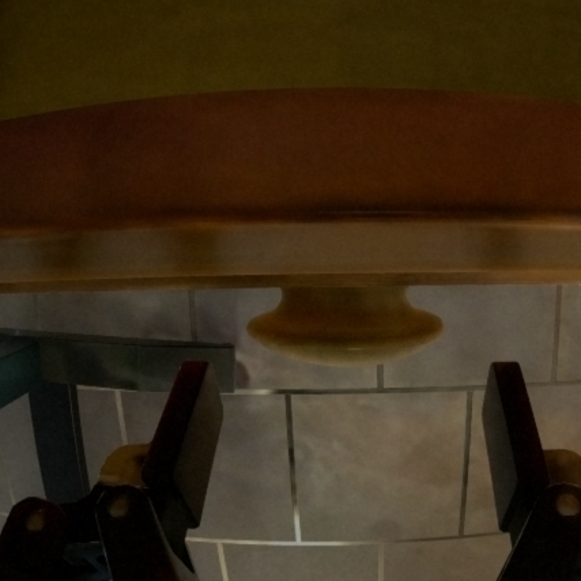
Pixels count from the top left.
(1) please estimate depth for the surface at (406, 10)
[millimeters]
Solution: 165 mm.
(2) How far is the surface at (7, 94) located from the surface at (512, 410), in millimeters?
Solution: 217 mm.
(3) For this image, determine the depth of the surface at (528, 110). [millimeters]
Solution: 34 mm.
(4) Relative to the camera, is the surface at (7, 94) farther off than the surface at (83, 577)? True or false?
Solution: True.
(5) is the surface at (344, 85) behind the surface at (306, 415) depth-wise
True or false?
Solution: False.
(6) the depth at the surface at (512, 410), in millimeters?
Solution: 100 mm.
(7) how far apart the surface at (406, 10) and the surface at (83, 577)
[millimeters]
Solution: 200 mm.
